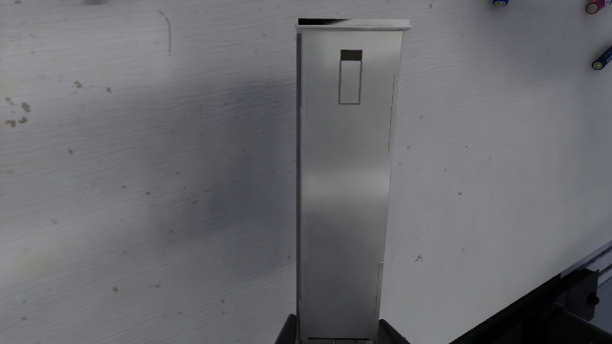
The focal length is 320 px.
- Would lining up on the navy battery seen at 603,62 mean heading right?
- Yes.
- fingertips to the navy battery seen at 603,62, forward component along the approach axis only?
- 24.4 cm.
